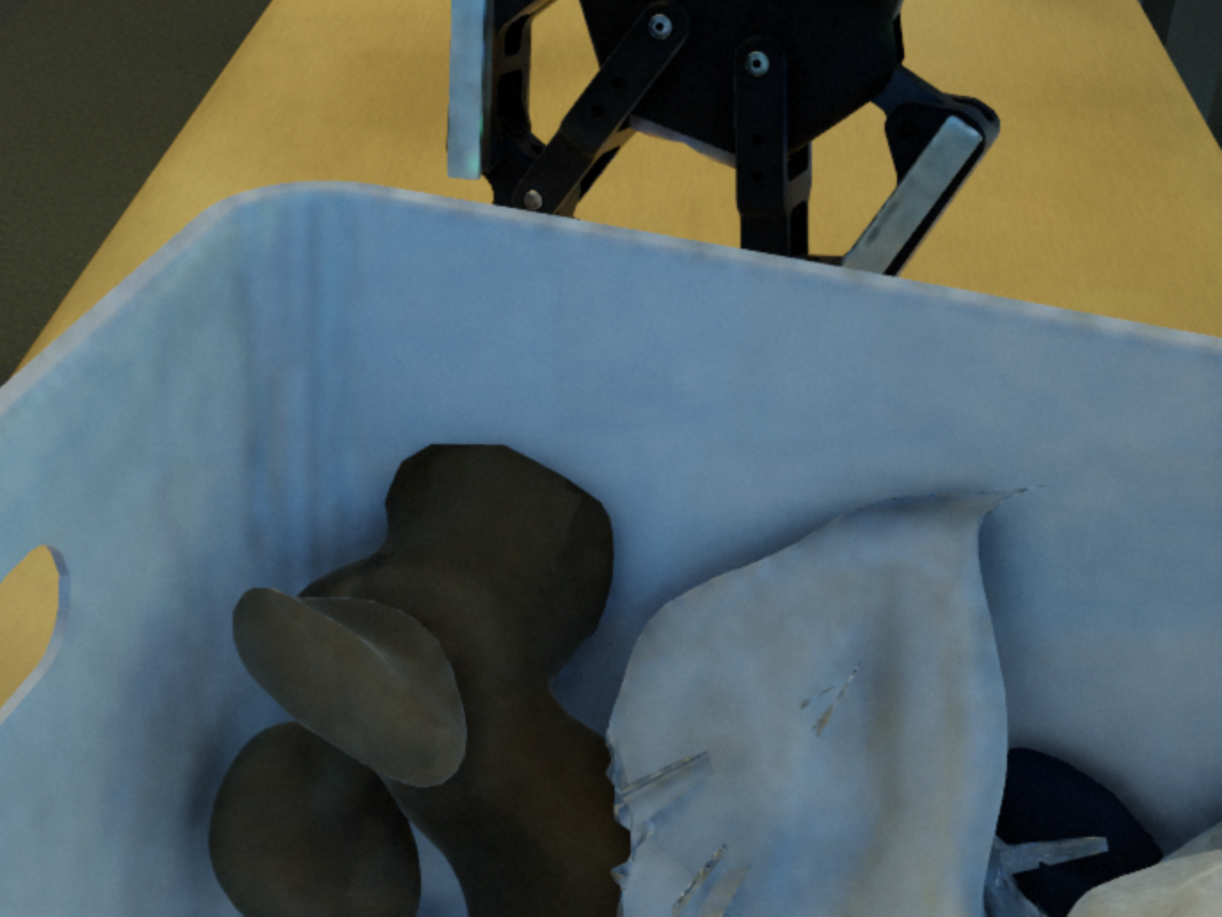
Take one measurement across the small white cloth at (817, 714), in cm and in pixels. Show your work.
Actual size ≈ 7.3 cm
Edges: (607, 728), (1005, 703)
Size in the image = √((1005 − 607)² + (728 − 703)²) = 399 px
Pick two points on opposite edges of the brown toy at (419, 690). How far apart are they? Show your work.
Actual size ≈ 8.9 cm
Edges: (419, 451), (419, 901)
Size in the image = 901 − 451 = 450 px
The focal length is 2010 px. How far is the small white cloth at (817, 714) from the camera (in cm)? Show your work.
Distance from the camera = focal length × actual size ÷ size in the image = 2010 × 7.3 ÷ 399 = 36.8 cm
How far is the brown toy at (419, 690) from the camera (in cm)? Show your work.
Distance from the camera = focal length × actual size ÷ size in the image = 2010 × 8.9 ÷ 450 = 39.8 cm
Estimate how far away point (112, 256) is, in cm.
75.3
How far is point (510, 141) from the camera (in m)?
0.52
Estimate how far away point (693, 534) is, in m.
0.40
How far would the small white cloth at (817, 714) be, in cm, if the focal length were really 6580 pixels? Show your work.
Distance from the camera = focal length × actual size ÷ size in the image = 6580 × 7.3 ÷ 399 = 120.4 cm
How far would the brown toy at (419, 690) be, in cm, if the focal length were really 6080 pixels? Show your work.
Distance from the camera = focal length × actual size ÷ size in the image = 6080 × 8.9 ÷ 450 = 120.2 cm
